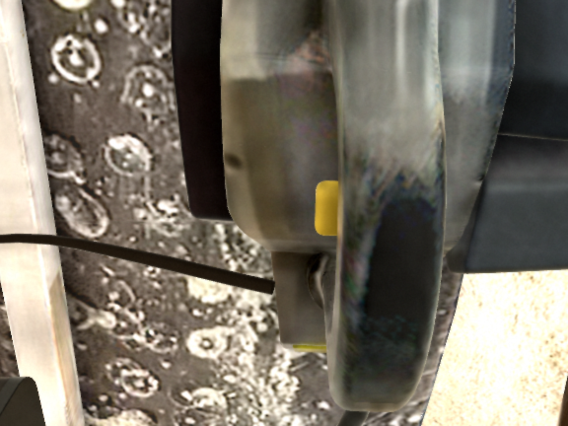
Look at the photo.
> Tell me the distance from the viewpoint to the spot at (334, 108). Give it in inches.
Approx. 9.2 in
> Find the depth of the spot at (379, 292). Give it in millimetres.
Approx. 188 mm
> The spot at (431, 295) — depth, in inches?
Approx. 7.4 in
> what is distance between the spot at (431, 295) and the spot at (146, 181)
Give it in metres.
Approx. 0.202 m
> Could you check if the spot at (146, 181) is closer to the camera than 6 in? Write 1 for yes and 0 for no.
0
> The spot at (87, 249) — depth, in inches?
Approx. 12.3 in
